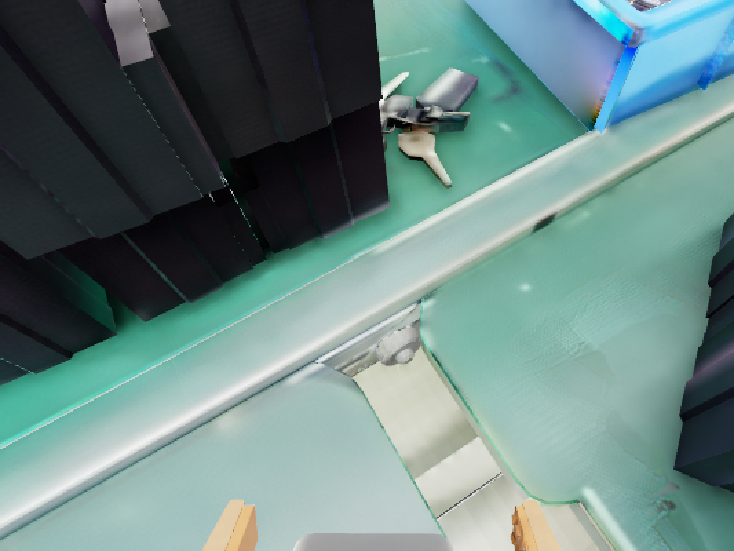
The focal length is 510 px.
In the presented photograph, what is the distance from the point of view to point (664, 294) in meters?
0.340

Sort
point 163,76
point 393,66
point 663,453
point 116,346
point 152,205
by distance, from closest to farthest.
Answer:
point 163,76 < point 152,205 < point 663,453 < point 116,346 < point 393,66

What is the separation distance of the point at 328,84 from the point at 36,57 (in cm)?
11.8

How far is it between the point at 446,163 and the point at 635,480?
0.257 meters

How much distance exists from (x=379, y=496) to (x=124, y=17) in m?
0.269

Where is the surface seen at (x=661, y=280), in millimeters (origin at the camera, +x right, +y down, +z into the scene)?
(206, 3, 345)

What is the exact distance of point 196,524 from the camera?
0.997 ft

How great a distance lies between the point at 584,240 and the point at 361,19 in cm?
23.2

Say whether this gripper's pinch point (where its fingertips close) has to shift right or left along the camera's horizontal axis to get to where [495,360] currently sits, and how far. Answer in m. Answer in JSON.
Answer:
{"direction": "right", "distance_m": 0.080}

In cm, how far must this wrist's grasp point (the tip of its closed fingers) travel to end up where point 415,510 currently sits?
16.5

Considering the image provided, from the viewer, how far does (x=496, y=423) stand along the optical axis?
1.022 feet

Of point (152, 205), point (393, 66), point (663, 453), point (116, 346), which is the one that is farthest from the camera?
point (393, 66)

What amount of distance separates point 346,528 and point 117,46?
0.263m

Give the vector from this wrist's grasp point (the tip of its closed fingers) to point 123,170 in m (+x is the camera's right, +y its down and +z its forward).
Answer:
(-0.107, -0.114, 0.074)

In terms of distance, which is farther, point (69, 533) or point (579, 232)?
point (579, 232)

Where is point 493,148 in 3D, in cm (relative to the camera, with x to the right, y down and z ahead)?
(10.3, -10.3, 40.8)

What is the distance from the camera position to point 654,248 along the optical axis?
0.357 metres

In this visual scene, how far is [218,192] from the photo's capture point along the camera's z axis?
1.047 ft

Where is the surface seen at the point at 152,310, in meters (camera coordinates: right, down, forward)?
(-0.147, 0.024, 0.357)

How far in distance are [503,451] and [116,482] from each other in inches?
9.34

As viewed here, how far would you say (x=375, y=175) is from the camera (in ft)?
1.150

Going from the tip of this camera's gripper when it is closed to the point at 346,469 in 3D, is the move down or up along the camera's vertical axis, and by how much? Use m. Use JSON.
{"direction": "down", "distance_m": 0.047}

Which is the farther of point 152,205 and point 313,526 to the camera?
point 313,526

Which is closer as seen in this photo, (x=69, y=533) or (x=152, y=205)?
(x=152, y=205)

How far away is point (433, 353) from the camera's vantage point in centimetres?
33.8

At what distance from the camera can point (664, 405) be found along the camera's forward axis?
305 millimetres

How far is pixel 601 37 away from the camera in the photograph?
34.6cm
